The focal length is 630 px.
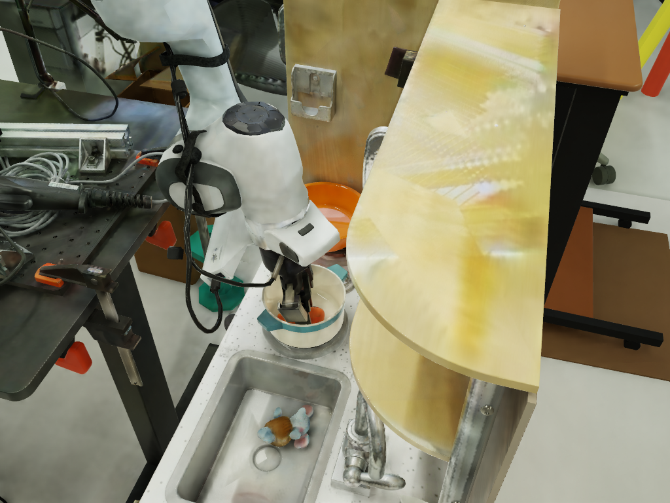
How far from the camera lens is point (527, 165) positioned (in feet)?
1.94

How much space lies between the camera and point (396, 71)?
3.175 feet

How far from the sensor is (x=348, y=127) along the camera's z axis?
1.06m

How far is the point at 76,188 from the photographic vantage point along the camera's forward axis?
0.88 meters

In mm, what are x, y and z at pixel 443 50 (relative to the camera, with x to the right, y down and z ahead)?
(130, -240, 757)

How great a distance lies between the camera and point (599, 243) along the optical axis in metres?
1.95

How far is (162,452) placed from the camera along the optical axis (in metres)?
1.30

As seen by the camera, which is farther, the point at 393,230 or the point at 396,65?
the point at 396,65

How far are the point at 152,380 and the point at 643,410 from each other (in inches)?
45.56

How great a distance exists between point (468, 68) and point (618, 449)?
111.5cm

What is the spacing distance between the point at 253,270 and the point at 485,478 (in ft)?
4.45

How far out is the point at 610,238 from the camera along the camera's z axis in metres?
1.97

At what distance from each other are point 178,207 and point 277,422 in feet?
1.12

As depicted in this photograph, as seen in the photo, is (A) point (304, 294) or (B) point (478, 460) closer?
(B) point (478, 460)

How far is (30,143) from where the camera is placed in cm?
97.0

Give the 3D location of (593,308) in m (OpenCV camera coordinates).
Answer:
(0.721, 0.159, 1.763)

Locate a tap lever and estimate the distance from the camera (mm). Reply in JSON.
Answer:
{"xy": [351, 479], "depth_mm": 756}

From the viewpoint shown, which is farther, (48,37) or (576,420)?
(576,420)
